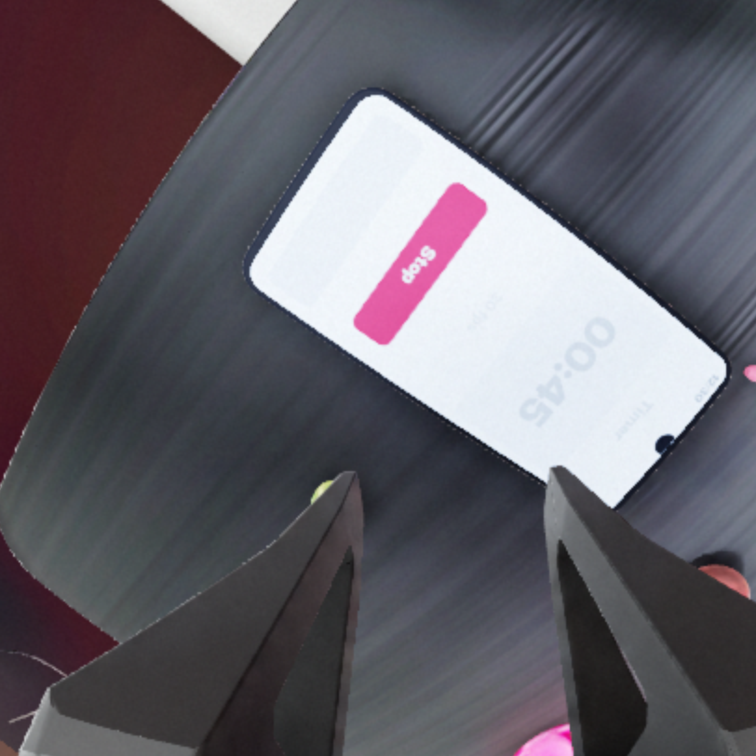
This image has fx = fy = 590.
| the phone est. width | 6.9 cm |
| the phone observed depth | 16.1 cm |
